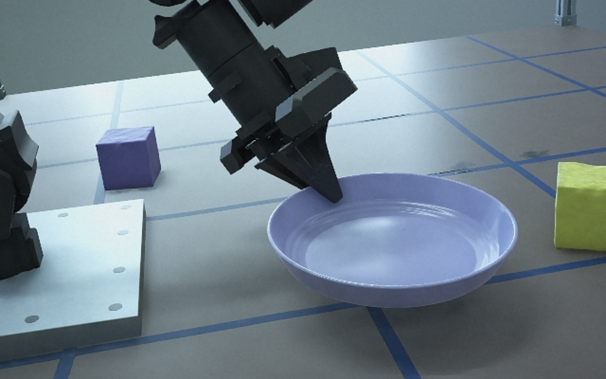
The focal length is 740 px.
Query: Which is the closer of the two, the purple block seen at column 119, row 150 or the spot at pixel column 521, row 99?
Result: purple block seen at column 119, row 150
Query: Pick the nearer of the spot at pixel column 240, row 205 and the light purple plate seen at column 422, row 218.
Result: light purple plate seen at column 422, row 218
Query: distance from camera to the spot at pixel column 4, row 297? [cm]
Result: 61.9
Query: Find the depth of the spot at pixel column 506, row 51. [cm]
Result: 138.9
